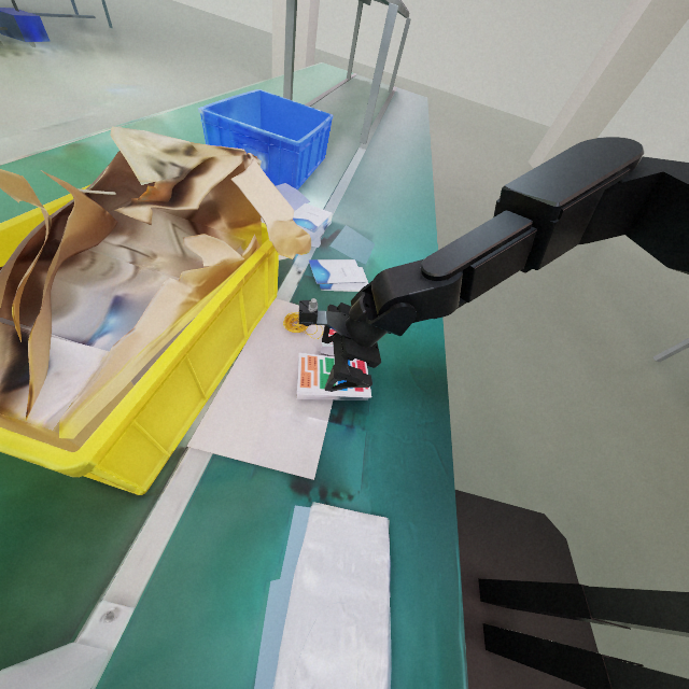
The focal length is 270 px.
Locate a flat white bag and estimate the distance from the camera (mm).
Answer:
(333, 646), 312 mm

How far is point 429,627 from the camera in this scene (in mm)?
351

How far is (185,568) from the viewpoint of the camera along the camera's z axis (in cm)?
33.7

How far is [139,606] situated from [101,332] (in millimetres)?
327

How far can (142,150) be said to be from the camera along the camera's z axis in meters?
0.435

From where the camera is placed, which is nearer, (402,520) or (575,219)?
(575,219)

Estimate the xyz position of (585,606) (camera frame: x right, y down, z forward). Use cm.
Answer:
(45.9, 50.1, 52.4)

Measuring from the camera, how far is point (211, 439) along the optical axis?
43.0 cm

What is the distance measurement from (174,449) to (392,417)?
14.40 inches

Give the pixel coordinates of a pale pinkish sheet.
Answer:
[264,416]

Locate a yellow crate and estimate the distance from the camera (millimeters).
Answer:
[129, 459], 328 millimeters

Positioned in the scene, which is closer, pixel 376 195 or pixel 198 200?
pixel 198 200

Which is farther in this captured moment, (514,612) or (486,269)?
(514,612)

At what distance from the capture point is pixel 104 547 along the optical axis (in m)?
0.336

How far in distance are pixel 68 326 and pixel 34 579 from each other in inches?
11.43

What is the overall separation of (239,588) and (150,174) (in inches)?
22.19

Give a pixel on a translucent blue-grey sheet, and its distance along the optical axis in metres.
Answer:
[348, 238], 0.887 metres

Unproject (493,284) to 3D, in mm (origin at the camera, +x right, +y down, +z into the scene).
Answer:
(203, -82, 375)

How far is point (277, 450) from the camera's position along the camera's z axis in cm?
44.1

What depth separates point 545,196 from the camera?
32.3 centimetres

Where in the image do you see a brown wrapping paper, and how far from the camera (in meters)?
(240,199), 0.503 meters

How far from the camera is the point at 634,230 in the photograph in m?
0.378
